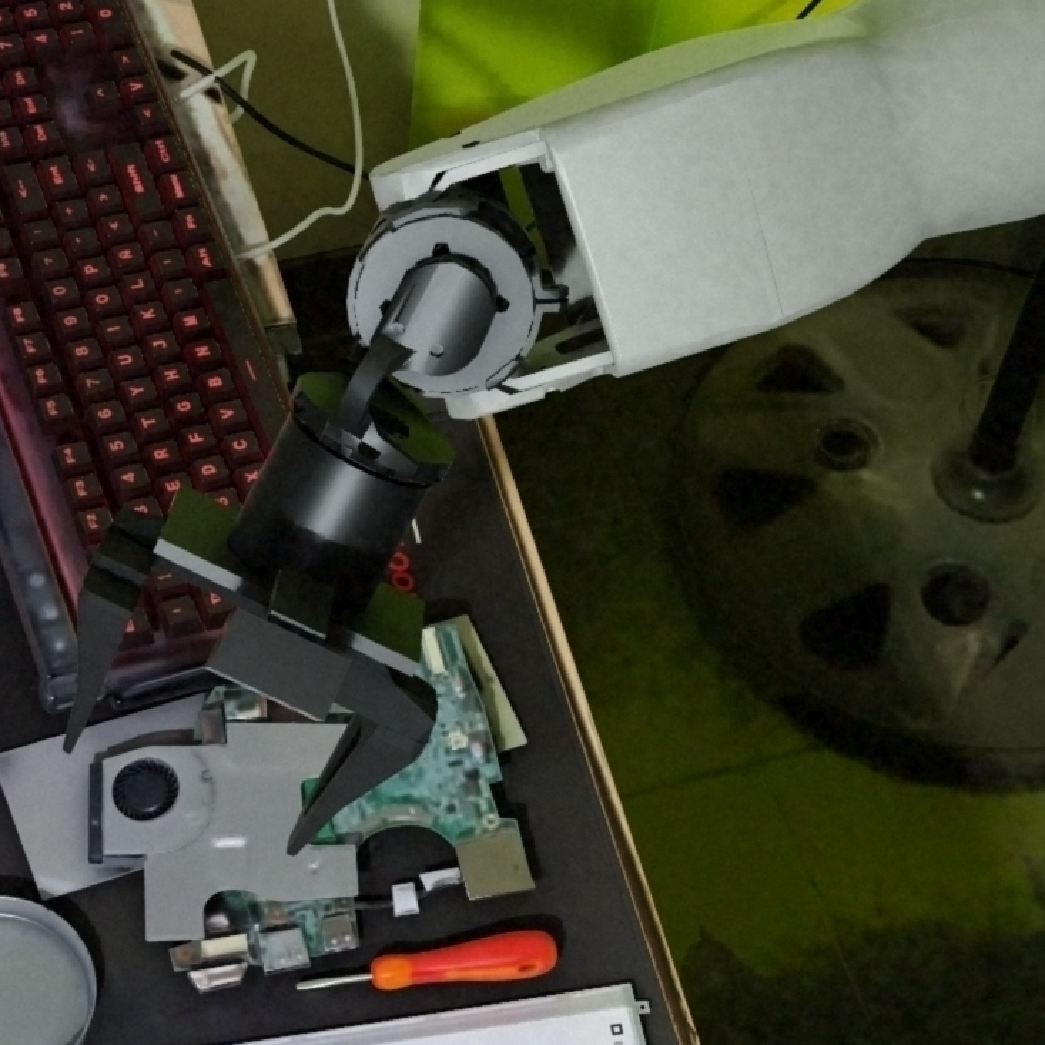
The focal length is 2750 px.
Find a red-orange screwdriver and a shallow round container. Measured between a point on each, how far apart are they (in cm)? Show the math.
Red-orange screwdriver: pixel (502, 955), depth ≈ 119.3 cm
Shallow round container: pixel (7, 963), depth ≈ 119.4 cm
Gap across the image ≈ 21.5 cm
Depth gap = 119.4 − 119.3 = 0.1 cm
Total distance = √(gap across the image² + depth gap²) = √(21.5² + 0.1²) = 21.5 cm
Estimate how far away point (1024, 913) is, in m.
2.063
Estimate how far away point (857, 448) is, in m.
2.179
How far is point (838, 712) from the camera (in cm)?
214.6
